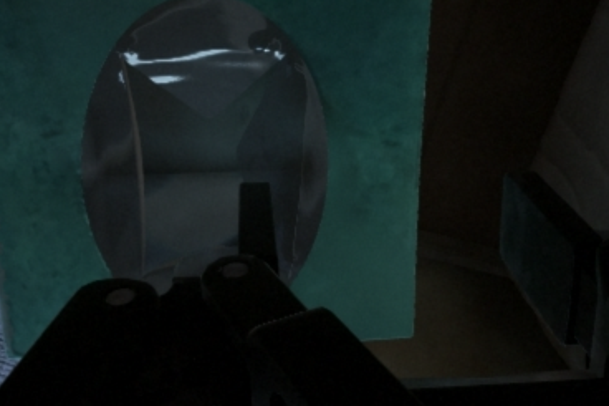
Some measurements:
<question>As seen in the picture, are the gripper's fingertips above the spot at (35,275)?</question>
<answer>yes</answer>
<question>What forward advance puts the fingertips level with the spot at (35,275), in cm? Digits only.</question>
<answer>2.1</answer>
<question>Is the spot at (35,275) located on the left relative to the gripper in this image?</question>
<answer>yes</answer>
